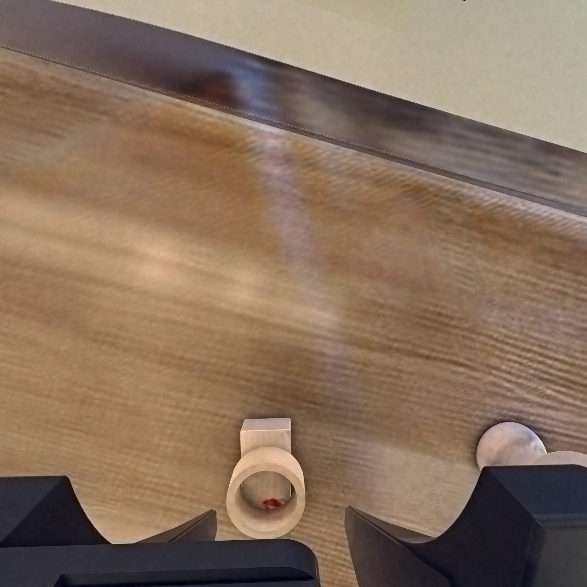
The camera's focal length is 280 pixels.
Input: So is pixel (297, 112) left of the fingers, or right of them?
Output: right
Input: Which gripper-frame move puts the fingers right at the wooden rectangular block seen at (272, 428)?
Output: left by 0.5 cm, up by 2.1 cm and forward by 3.5 cm
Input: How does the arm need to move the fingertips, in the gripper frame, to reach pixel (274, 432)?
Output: left by 0.4 cm, up by 2.0 cm and forward by 3.3 cm
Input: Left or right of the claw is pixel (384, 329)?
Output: right
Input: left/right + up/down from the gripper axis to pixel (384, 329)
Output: right by 6.6 cm and up by 7.3 cm
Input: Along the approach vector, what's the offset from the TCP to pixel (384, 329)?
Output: roughly 5.8 cm
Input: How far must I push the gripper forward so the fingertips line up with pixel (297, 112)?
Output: roughly 7.8 cm
